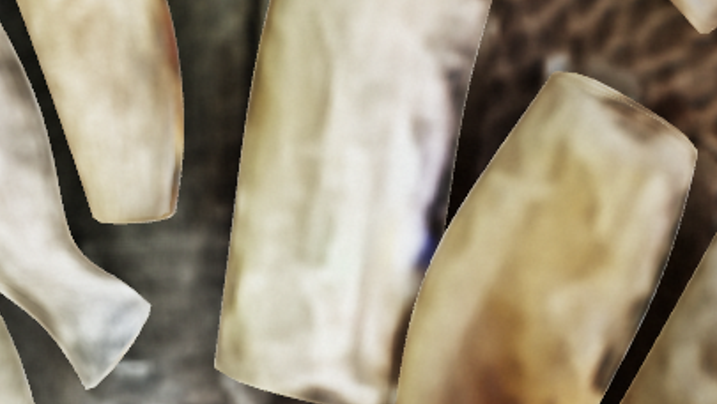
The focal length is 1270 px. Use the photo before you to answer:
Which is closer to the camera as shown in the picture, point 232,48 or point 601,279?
point 601,279

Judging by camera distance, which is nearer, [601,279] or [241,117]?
[601,279]

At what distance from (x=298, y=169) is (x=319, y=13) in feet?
0.083

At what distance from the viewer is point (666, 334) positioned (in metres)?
0.193

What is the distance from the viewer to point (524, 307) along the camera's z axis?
19.6cm

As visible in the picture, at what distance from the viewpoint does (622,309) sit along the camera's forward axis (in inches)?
7.65

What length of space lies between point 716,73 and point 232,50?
81 millimetres

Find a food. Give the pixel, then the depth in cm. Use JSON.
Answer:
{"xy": [346, 112], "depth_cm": 20.5}

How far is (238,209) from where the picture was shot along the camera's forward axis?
21.1cm

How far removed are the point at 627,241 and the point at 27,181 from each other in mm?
96

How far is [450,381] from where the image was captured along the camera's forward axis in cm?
20.0

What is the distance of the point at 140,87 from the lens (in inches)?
8.04

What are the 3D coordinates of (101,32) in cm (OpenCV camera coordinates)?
(-4.1, -2.7, 20.3)

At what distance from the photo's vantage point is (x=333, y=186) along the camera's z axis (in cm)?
20.6

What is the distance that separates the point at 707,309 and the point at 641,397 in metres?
0.017

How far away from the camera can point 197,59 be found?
22.0 cm

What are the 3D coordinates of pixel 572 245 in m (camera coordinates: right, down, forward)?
(0.033, 0.007, 0.194)
